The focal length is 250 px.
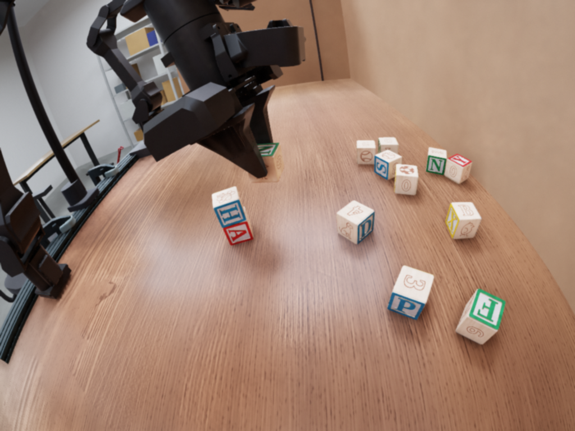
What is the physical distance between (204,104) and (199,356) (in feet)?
0.656

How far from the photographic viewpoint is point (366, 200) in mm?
312

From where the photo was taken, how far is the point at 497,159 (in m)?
0.246

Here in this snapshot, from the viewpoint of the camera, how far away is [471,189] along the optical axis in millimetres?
290

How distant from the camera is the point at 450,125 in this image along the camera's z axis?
34.8 cm

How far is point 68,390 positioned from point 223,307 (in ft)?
0.726

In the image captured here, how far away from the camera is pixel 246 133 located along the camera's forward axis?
19.7cm

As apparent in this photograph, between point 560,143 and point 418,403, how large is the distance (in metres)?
0.272

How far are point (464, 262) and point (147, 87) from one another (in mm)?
758

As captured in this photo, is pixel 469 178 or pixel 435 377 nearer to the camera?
pixel 435 377

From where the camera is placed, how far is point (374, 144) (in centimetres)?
36.5

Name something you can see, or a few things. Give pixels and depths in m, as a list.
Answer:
- white cube [359, 220]: 0.243 m

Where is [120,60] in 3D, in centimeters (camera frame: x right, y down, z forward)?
(-45.1, -41.8, 47.8)

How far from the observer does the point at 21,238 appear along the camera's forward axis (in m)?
0.190

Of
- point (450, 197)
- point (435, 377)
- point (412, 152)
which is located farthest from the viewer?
point (412, 152)

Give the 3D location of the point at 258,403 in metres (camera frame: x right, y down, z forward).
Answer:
(-0.022, 0.143, 0.152)

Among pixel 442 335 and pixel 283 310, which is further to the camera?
pixel 283 310

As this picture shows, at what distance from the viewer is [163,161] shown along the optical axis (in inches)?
21.87
